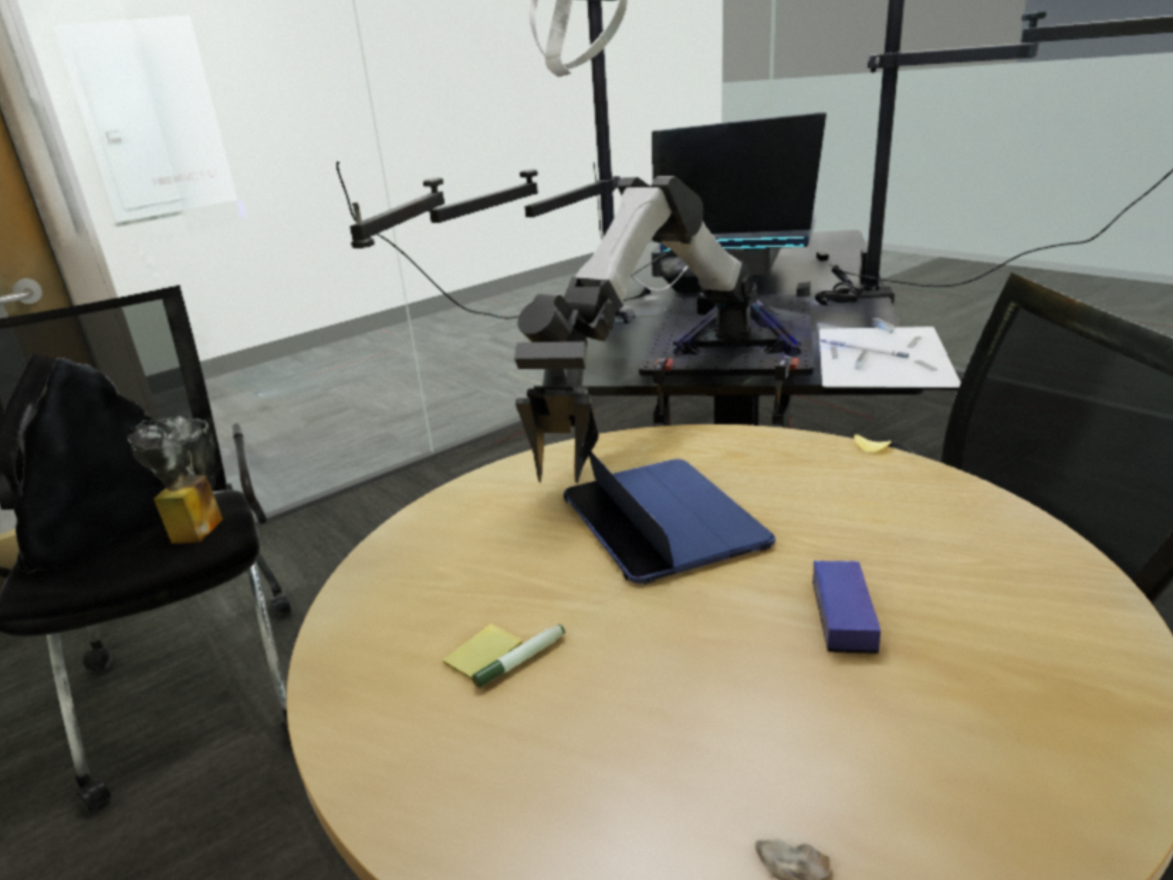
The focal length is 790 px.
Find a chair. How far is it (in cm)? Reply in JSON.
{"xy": [78, 592], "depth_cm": 154.8}
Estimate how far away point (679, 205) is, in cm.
120.1
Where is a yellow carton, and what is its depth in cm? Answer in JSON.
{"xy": [199, 518], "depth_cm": 166.3}
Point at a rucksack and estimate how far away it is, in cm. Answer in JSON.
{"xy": [67, 430], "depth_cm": 161.6}
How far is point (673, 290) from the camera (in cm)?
195.9
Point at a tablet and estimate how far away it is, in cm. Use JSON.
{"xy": [648, 545], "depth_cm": 100.5}
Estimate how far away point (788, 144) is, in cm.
163.0
